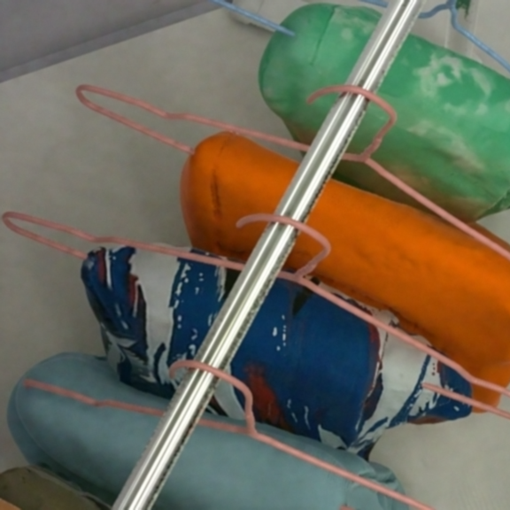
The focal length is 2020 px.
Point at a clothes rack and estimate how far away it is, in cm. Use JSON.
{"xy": [154, 472], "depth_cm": 112.3}
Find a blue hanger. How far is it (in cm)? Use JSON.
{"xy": [451, 3], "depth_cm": 127.9}
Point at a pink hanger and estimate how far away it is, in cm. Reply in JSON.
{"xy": [379, 323], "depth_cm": 129.3}
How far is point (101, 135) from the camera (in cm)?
165.9
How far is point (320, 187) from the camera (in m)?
1.180
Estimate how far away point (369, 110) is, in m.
1.411
